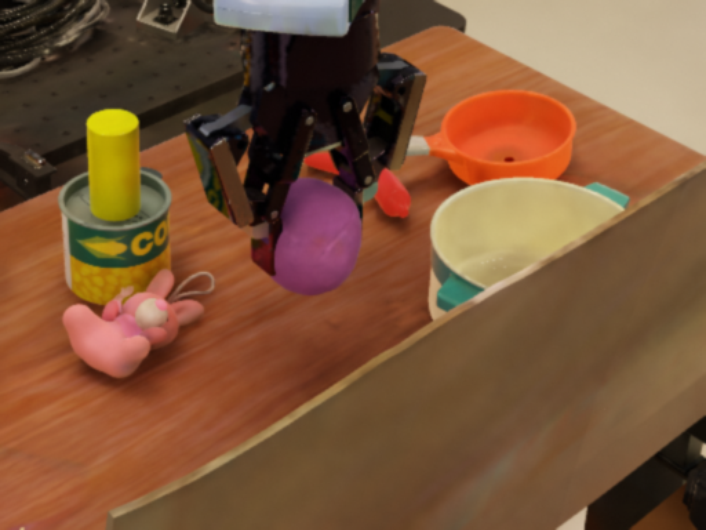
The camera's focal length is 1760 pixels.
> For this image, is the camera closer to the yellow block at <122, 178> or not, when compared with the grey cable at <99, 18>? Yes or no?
yes
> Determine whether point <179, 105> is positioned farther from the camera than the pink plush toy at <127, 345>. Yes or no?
yes
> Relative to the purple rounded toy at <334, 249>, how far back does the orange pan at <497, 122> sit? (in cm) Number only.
25.0
